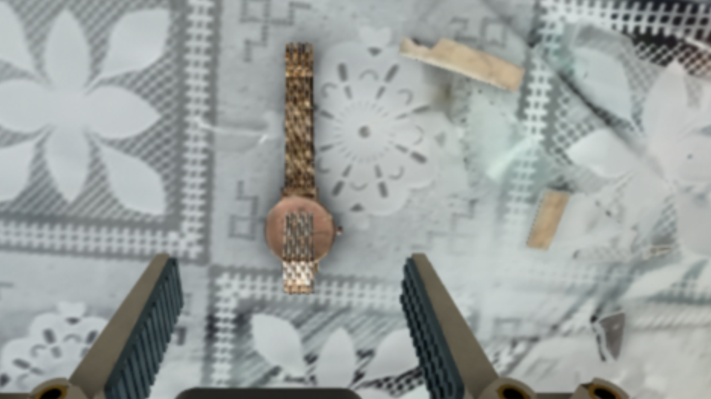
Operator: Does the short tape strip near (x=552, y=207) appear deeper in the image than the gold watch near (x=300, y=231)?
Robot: Yes
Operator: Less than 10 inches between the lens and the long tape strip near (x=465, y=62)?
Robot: Yes
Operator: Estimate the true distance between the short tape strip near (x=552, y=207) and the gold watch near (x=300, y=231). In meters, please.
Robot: 0.123
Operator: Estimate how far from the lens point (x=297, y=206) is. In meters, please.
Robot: 0.205
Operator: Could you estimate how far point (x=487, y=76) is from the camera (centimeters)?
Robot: 21.1
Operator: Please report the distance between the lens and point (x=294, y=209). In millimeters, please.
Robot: 205
